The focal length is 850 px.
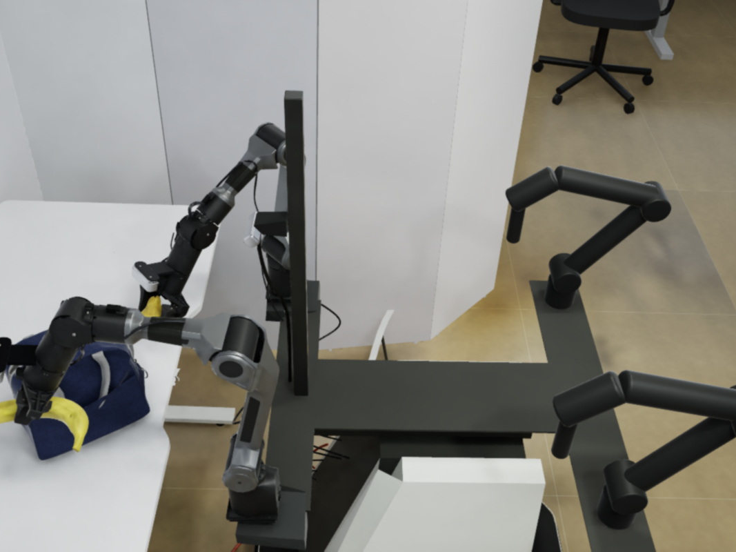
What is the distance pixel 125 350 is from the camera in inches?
65.29

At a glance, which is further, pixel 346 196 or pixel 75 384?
pixel 346 196

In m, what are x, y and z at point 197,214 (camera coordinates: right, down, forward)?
(-0.349, -0.127, 1.755)

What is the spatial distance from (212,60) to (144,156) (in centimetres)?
38.8

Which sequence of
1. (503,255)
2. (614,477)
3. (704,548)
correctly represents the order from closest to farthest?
(614,477) < (704,548) < (503,255)

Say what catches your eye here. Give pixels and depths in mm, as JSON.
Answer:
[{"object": "yellow banana", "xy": [58, 408], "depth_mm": 1405}]

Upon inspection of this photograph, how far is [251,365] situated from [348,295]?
1.549 metres

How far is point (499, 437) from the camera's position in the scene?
1.880 m

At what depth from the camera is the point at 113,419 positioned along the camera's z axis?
5.583ft

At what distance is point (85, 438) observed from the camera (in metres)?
1.680

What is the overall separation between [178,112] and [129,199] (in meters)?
0.363

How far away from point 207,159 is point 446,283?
0.935m

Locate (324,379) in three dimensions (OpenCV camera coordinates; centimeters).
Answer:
(-9.6, 22.9, 188.4)

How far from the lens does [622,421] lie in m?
2.798

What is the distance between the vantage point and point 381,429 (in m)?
1.783

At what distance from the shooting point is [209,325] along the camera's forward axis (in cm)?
132.1

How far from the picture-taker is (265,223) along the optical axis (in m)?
1.549

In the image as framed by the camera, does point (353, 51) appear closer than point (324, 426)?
No
